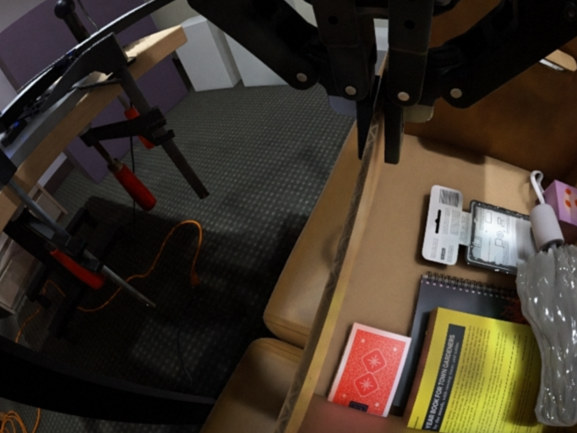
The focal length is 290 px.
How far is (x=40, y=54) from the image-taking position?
98.1cm

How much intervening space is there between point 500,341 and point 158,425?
0.941 metres

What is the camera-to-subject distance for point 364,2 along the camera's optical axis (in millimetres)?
66

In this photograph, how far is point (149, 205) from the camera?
37.0cm

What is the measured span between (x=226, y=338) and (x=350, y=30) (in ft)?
2.931

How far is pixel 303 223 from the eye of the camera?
101.4 cm

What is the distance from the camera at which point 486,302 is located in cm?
27.3

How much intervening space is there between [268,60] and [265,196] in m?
1.043

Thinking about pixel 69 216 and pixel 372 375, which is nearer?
pixel 372 375

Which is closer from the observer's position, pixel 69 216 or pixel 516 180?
pixel 516 180

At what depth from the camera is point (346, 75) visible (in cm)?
9.1

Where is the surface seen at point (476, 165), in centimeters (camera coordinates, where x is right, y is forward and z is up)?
(28.1, 36.6, 7.6)

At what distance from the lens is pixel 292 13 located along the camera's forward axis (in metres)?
0.096

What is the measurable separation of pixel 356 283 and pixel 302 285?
84 millimetres

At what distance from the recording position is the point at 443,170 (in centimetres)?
37.0

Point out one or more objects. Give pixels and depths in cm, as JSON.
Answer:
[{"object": "clear folded umbrella", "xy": [567, 309], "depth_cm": 17.1}, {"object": "blister pack", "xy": [502, 246], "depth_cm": 28.8}]

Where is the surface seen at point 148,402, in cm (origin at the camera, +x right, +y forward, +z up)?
(-26.5, 42.5, -35.0)
